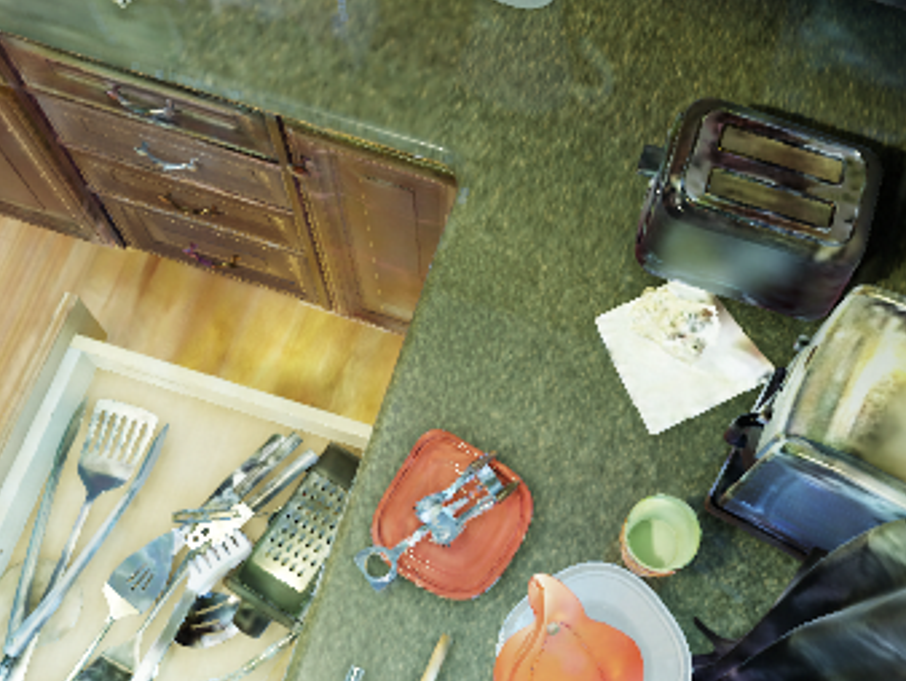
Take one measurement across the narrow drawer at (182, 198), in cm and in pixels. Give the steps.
Real size ≈ 36.4 cm
Edge pixels: (78, 167), (300, 234)
Size in the image = √((300 - 78)² + (234 - 167)²) = 232 px
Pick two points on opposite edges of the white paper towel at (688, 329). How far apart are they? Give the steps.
Real size ≈ 11.0 cm
Edge pixels: (635, 302), (718, 344)
Size in the image = √((718 - 635)² + (344 - 302)²) = 93 px
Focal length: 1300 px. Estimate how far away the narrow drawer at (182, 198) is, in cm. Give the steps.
Distance from the camera = focal length · real size / size in the image = 1300 · 36.4 / 232 = 204.0 cm
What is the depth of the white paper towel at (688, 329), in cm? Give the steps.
Distance from the camera = focal length · real size / size in the image = 1300 · 11.0 / 93 = 153.8 cm
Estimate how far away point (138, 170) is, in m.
1.97
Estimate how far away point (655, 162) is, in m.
1.48
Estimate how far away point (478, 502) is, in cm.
141.6
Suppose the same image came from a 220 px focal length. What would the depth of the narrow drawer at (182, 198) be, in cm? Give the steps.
Distance from the camera = focal length · real size / size in the image = 220 · 36.4 / 232 = 34.5 cm
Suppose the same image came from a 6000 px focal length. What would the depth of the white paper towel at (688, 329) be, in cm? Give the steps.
Distance from the camera = focal length · real size / size in the image = 6000 · 11.0 / 93 = 709.7 cm
